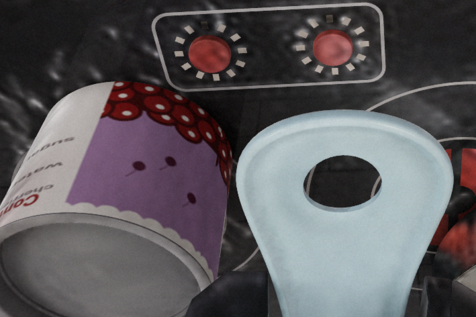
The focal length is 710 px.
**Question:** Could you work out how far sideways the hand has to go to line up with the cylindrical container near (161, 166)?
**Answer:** Left: 5 cm.

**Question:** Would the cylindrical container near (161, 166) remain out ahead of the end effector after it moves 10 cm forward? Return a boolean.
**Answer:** False

